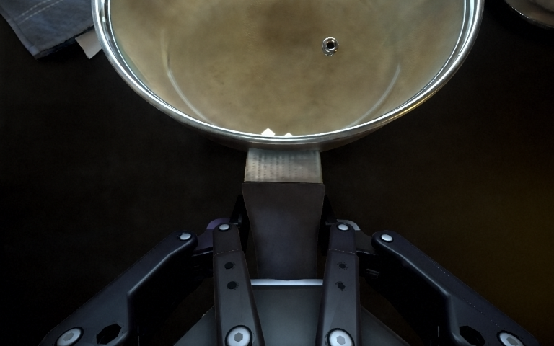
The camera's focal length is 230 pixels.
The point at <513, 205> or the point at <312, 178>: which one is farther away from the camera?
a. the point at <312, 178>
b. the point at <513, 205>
b
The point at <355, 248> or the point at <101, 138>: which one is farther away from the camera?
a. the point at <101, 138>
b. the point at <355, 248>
a
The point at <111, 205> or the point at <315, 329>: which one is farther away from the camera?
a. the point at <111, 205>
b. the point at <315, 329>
a
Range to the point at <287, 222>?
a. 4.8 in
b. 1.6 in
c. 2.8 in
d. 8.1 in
a
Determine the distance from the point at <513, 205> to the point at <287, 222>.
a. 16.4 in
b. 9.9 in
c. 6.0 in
b
